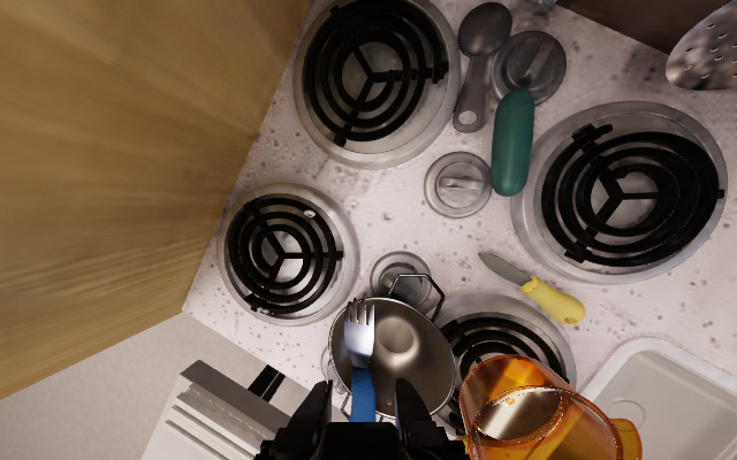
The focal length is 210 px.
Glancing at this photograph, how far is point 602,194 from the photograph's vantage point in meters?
0.16

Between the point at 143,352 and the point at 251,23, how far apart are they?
1.46 meters

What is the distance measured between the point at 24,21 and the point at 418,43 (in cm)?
18.4

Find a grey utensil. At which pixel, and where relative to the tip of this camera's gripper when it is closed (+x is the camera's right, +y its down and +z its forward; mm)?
[492, 27], offset (91, -255, 8)

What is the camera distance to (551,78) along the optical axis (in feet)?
0.50

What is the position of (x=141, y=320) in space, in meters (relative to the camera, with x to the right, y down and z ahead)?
(-0.194, 0.077, 0.182)

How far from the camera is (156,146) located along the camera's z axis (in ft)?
0.42

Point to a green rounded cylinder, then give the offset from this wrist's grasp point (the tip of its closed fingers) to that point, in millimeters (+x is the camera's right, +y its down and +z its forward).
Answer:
[510,112], offset (101, -191, 2)

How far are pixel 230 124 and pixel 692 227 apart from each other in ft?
1.10

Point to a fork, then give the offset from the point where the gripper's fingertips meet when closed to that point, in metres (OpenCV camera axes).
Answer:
(364, 403), offset (0.000, 0.019, 0.015)

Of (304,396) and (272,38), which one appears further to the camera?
(304,396)

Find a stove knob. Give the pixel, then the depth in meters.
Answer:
[460,178], 0.156 meters

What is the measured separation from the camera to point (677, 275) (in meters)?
0.16

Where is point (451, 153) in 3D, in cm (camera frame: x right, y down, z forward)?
(6.7, -6.1, 17.1)

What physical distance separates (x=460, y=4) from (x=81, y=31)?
0.728 ft

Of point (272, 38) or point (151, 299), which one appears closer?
point (272, 38)

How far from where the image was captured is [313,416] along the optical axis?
0.359 feet

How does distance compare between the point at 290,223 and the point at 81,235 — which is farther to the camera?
the point at 290,223

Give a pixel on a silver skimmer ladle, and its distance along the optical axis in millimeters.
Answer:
[716, 75], 100 millimeters

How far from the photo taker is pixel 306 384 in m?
0.21

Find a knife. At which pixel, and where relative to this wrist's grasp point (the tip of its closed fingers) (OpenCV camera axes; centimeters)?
(552, 303), offset (14.0, -5.5, 1.5)

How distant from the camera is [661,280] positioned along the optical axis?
0.541 ft

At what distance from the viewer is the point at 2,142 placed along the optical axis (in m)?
0.08
